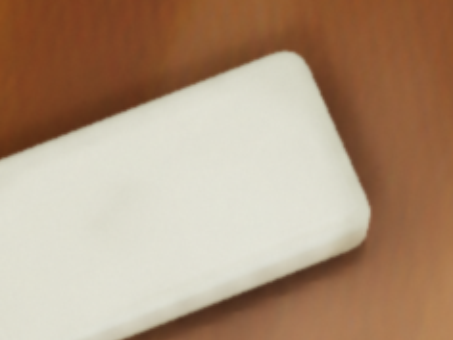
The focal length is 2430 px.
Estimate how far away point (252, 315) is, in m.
0.305
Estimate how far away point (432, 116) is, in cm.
31.0
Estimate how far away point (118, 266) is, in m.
0.296
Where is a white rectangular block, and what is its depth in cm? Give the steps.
Position in the image: (164, 208)
Endpoints: (118, 113), (195, 310)
Span in pixels = √((195 - 118)² + (310 - 113)²) = 212 px
Real span ≈ 2.6 cm
Distance = focal length × real span / span in pixels = 2430 × 2.6 / 212 = 29.8 cm
